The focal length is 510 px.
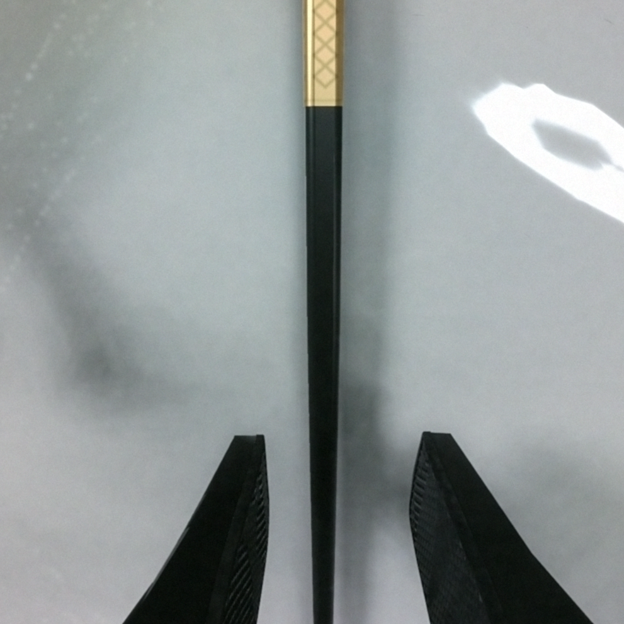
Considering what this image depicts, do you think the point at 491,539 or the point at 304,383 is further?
the point at 304,383

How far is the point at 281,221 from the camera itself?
4.28 inches

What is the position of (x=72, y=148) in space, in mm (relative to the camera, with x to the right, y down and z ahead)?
(-49, -34, 105)

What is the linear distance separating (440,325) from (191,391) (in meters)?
0.061

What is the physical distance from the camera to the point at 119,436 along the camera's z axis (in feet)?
0.413

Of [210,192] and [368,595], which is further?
[368,595]

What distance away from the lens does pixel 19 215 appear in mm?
109

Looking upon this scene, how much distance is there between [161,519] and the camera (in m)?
0.133

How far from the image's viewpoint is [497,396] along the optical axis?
0.121 meters

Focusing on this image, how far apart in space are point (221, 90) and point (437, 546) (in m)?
0.094

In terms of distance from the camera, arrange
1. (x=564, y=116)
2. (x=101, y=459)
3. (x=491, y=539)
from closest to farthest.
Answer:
(x=491, y=539), (x=564, y=116), (x=101, y=459)

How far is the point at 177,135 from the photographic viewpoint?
10.4 centimetres

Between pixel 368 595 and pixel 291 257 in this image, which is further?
pixel 368 595

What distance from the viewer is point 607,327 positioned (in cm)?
11.5

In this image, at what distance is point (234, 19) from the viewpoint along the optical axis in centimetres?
9.7

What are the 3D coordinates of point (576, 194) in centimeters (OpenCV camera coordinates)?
(5.5, -2.5, 10.6)

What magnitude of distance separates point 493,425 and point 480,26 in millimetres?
87

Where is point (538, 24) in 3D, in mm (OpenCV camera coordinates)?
(43, -54, 96)

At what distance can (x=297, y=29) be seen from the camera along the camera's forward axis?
97mm

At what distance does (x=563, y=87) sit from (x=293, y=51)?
53 millimetres

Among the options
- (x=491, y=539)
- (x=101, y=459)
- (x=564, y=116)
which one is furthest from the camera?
(x=101, y=459)

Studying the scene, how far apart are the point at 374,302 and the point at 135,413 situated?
0.209 ft

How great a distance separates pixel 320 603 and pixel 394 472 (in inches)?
1.50
